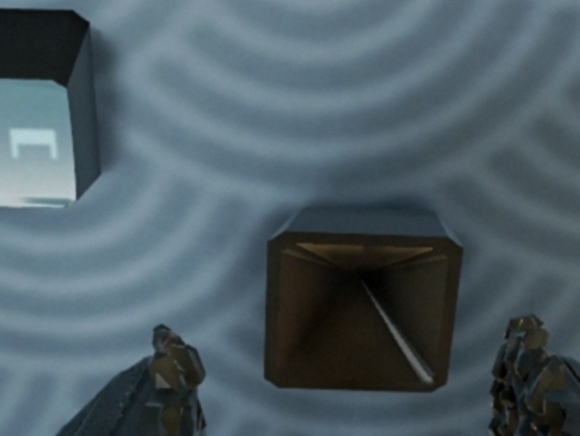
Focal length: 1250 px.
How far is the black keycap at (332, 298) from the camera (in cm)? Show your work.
Real size: about 1.8 cm
Edge pixels: (265, 296), (456, 302)
Apparent size = sqrt((456 - 265)^2 + (302 - 296)^2) = 191 px
Distance from the camera = focal length * real size / apparent size = 1250 * 1.8 / 191 = 11.8 cm
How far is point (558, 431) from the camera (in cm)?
8.0
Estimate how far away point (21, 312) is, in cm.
13.1
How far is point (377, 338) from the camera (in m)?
0.124
